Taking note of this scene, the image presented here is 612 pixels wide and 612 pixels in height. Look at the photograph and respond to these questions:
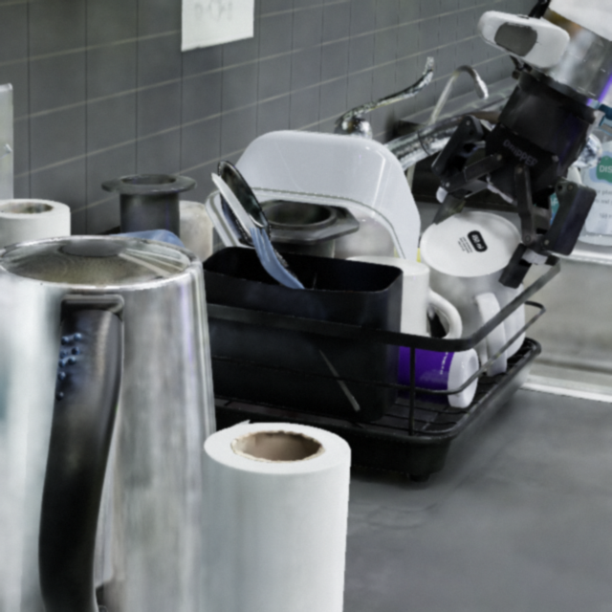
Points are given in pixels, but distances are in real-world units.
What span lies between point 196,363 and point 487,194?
135.8 cm

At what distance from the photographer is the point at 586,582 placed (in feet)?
3.445

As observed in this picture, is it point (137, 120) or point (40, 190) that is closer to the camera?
point (40, 190)

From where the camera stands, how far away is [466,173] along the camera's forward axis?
133.5 centimetres

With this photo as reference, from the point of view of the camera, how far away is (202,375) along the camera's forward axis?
877mm

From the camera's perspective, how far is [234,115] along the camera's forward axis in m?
1.729

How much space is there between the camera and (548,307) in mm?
1954

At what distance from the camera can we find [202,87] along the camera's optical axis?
5.392 feet

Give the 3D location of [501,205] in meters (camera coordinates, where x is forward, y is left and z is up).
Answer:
(2.175, -0.268, 0.138)

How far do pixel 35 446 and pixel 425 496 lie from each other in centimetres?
41.8

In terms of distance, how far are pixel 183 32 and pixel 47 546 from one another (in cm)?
89.9

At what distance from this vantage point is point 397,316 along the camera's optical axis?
46.80 inches

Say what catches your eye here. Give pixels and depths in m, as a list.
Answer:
- white plastic container (335, 166): 1.333 m
- black dish rack (327, 330): 1.174 m
- faucet (355, 122): 1.719 m
- white paper towel roll (295, 502): 0.669 m

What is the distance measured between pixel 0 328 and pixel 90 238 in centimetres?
10.6

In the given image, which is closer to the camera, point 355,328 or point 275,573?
point 275,573

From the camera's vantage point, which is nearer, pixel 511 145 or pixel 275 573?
pixel 275 573

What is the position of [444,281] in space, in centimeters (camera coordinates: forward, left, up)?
(131.5, -11.5, 2.0)

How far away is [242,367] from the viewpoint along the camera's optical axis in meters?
1.225
